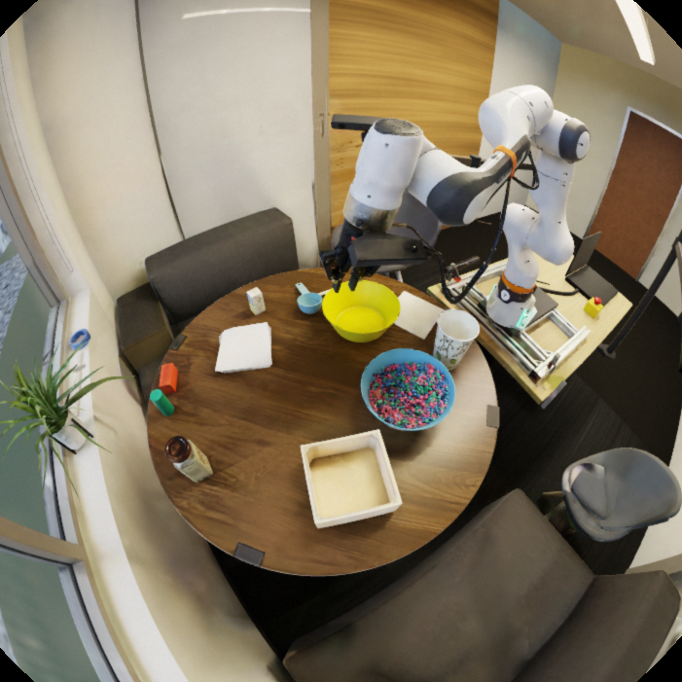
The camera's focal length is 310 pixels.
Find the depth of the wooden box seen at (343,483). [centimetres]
Around 49.0 centimetres

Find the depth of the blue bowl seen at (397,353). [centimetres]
Around 60.7 centimetres

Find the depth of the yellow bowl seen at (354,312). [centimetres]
Around 76.1 centimetres

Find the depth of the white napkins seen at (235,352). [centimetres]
Around 66.8 centimetres

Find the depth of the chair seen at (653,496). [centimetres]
Around 64.1 centimetres

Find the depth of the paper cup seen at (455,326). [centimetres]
Around 63.6 centimetres

